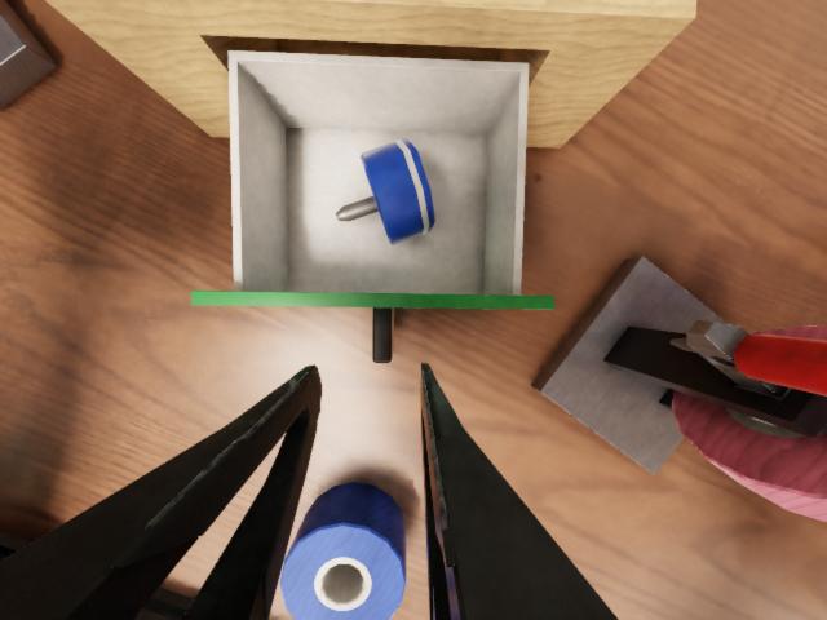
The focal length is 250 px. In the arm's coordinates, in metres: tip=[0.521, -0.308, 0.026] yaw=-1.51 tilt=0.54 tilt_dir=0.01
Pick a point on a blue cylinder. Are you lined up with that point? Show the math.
Blue cylinder: at (390, 164)
Spot straight below the gripper: (379, 354)
Error right in the image ≈ 0.008 m
Error up in the image ≈ 0.089 m
Image right, in the arm's axes = (cos(yaw), sin(yaw)) = (cos(-1.51), sin(-1.51)) = (0.061, -0.998)
Image up, in the arm's axes = (-sin(yaw), cos(yaw)) = (0.998, 0.061)
Move = error right × image right + error up × image up = 0.008 × (0.061, -0.998) + 0.089 × (0.998, 0.061) = (0.089, -0.003) m
Target = tip + move = (0.521, -0.308) + (0.089, -0.003) = (0.610, -0.311) m
Length of the move = √(0.089² + (-0.003)²) = 0.089 m
Lined up (within 0.02 m)? 0.089 ≥ 0.02, so no
